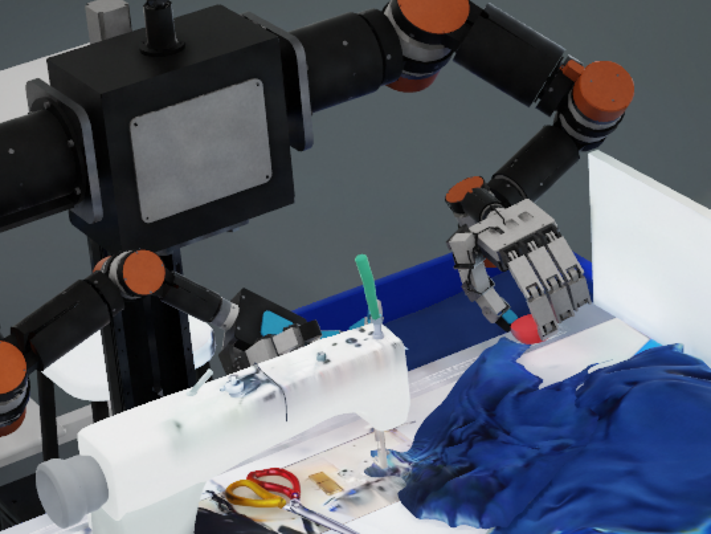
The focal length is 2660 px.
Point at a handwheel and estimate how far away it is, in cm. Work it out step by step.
Position in the image: (54, 484)
Opposite edges: (62, 460), (83, 516)
Size in the image = √((83 − 62)² + (516 − 460)²) = 60 px
Actual size ≈ 8.0 cm
Distance = focal length × actual size / size in the image = 2660 × 8.0 / 60 = 354.7 cm
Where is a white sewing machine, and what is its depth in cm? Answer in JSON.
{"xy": [370, 370], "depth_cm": 364.2}
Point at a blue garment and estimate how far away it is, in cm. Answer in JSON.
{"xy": [514, 440], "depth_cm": 377.3}
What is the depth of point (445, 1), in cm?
415.9
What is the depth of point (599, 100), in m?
4.062
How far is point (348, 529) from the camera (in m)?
3.646
